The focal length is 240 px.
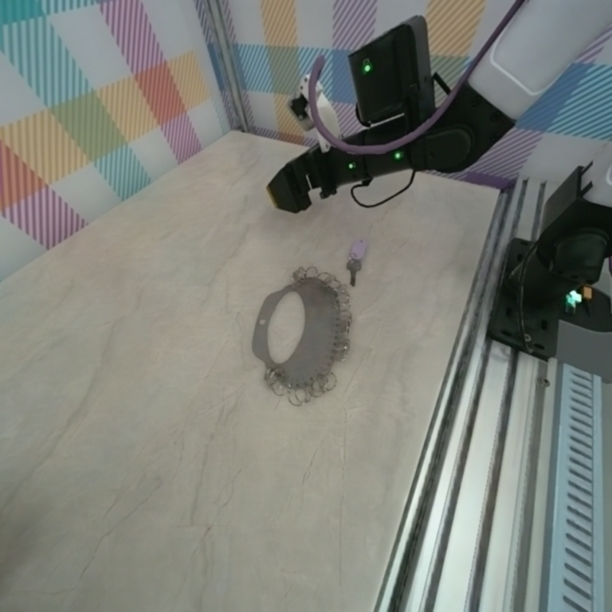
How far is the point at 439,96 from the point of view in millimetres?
464

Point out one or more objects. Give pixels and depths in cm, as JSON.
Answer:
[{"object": "keys", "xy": [358, 251], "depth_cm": 39.4}, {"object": "grey metal plate", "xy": [313, 348], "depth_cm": 30.9}]

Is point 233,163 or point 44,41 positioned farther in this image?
point 233,163

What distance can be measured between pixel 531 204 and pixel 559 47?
1.187 ft

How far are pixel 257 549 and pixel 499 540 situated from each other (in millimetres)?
215

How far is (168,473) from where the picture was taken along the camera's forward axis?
0.817 ft

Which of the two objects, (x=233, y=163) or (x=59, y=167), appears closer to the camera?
(x=59, y=167)

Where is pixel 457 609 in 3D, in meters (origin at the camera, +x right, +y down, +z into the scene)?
(0.121, 0.244, 0.189)

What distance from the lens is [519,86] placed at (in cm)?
18.5

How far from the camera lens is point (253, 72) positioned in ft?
2.009

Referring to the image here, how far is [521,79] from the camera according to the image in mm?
183

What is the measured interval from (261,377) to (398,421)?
0.550ft

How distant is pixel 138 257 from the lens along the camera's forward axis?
426mm

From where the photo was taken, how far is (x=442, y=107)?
20.9 centimetres

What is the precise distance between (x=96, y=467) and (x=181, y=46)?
0.798m

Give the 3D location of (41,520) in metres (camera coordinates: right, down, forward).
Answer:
(-0.264, 0.215, 0.235)

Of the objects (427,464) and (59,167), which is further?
(59,167)

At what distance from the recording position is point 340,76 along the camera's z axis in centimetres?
52.4
